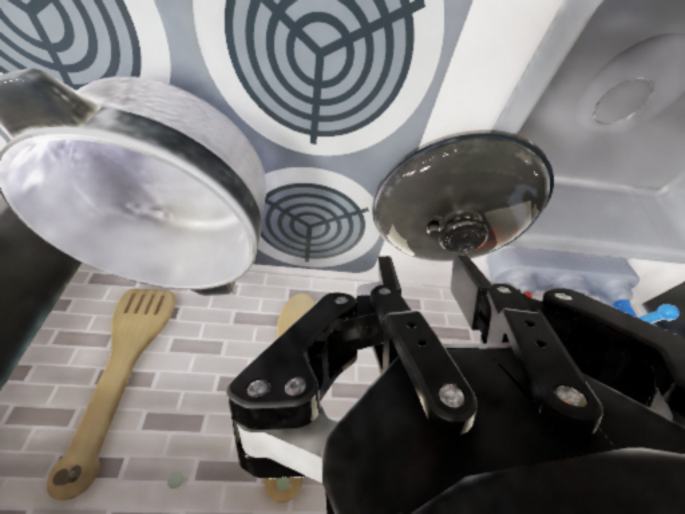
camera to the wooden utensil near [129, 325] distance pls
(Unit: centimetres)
25.9 cm
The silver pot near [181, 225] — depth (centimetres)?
24.7 cm
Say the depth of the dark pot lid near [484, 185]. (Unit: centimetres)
19.0 cm
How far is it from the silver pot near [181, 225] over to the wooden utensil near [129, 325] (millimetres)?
96 mm
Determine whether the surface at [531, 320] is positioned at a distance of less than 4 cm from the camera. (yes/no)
No
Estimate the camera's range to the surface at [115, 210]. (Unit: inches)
8.7 in
